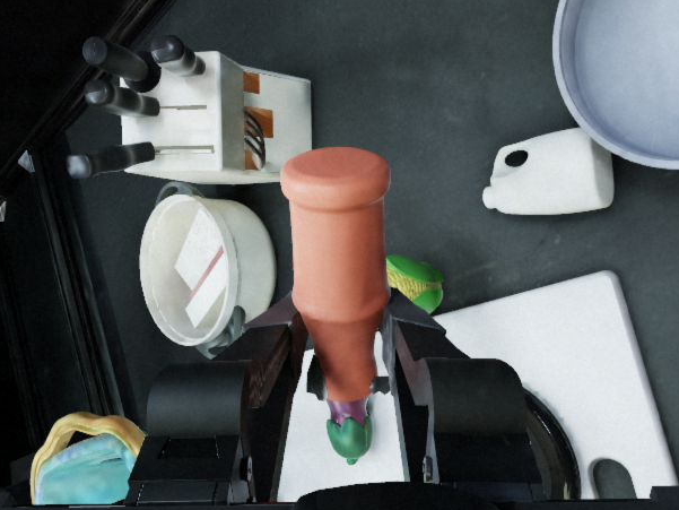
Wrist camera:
**Question:** Tell me the distance between point (x=350, y=291) and the black knife handle seen at (x=127, y=153). (Unit: centimeters)
**Answer:** 23.2 cm.

**Question:** Depth check: is the toy bottle seen at (x=334, y=216) in front of the small white toy jug seen at (x=560, y=165) from the camera's point of view? Reply YES or NO.
**Answer:** YES.

**Question:** What is the direct line distance between point (x=137, y=195) and the toy bottle seen at (x=334, y=216)? (Unit: centimeters)
**Answer:** 52.1 cm.

**Question:** Estimate the distance between the camera and point (x=137, y=195). (Unit: centimeters)
**Answer:** 64.3 cm.

**Question:** How far are the small white toy jug seen at (x=560, y=165) and the green leaf seen at (x=409, y=265) from each other? (Unit: centimeters)
**Answer:** 10.4 cm.

**Question:** the depth at point (x=438, y=92)? (Unit: centimeters)
**Answer:** 40.3 cm.

**Question:** The toy fork seen at (x=261, y=161) and point (x=438, y=92): distance? (Unit: centimeters)
**Answer:** 11.9 cm.

